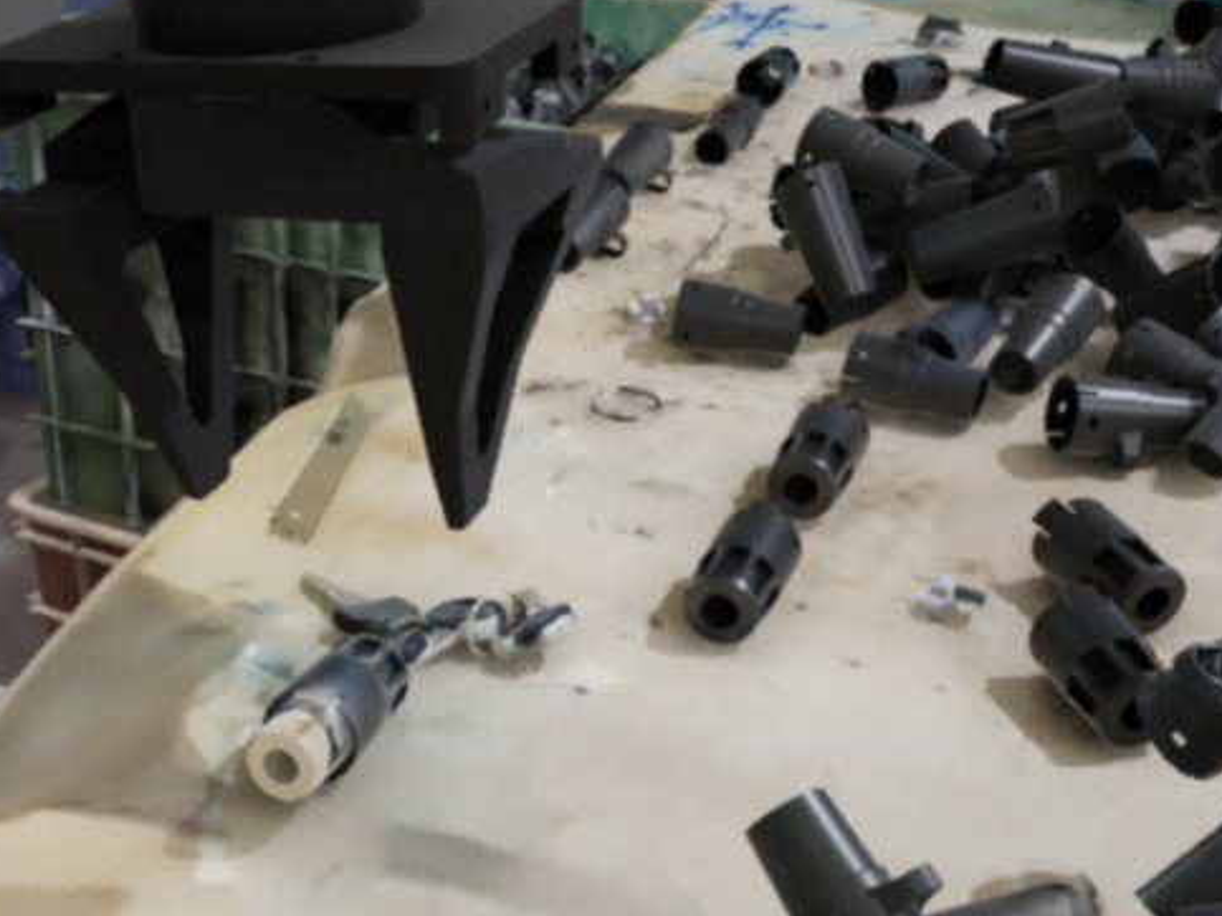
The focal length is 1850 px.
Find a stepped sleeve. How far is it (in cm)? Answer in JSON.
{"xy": [1109, 406], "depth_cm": 58.3}
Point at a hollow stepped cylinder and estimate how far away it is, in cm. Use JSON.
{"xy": [724, 135], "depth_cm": 84.6}
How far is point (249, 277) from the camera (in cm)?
144.4
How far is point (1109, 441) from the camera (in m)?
0.588
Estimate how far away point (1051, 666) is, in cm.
48.2
